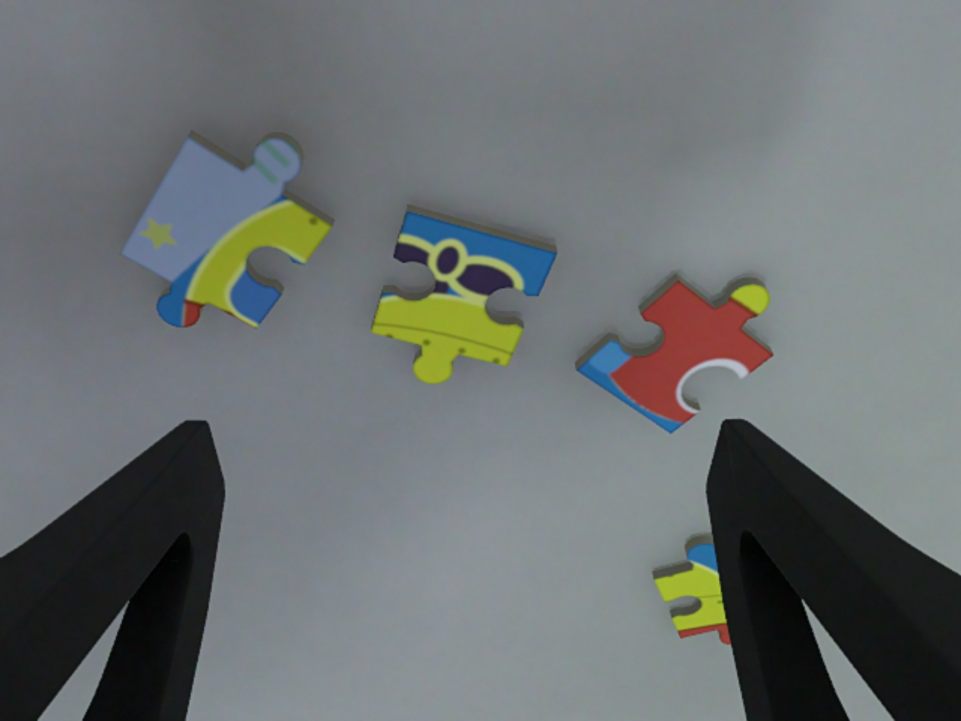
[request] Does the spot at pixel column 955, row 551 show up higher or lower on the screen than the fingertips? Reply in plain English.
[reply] In the photo, the spot at pixel column 955, row 551 appears lower than the fingertips.
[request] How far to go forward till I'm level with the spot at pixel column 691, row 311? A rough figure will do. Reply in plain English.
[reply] The spot at pixel column 691, row 311: 5 centimeters.
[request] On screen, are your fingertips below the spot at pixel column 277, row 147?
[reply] Yes.
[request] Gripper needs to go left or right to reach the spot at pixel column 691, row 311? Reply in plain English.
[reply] It's right for the spot at pixel column 691, row 311.
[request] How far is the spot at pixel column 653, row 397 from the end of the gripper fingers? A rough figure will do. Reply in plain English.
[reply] Around 7 centimeters to the spot at pixel column 653, row 397.
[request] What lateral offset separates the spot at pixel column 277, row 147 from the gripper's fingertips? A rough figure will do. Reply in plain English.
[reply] 3 centimeters to the left to line up with the spot at pixel column 277, row 147.
